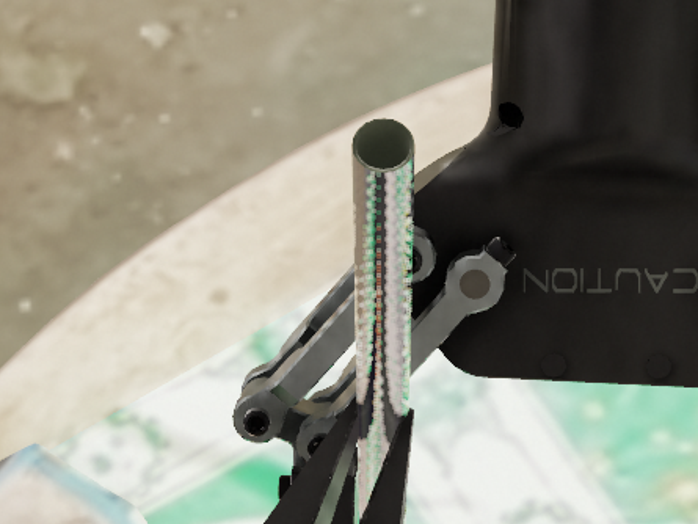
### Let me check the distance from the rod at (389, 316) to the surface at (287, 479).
Best guess: 17.7 centimetres.

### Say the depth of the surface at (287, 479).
51.3 centimetres from the camera.

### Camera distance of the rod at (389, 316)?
Maybe 34.1 centimetres.

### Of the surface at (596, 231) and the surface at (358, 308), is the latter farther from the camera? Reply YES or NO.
NO

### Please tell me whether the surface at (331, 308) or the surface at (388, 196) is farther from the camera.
It would be the surface at (331, 308).

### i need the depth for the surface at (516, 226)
The depth is 48.8 centimetres.

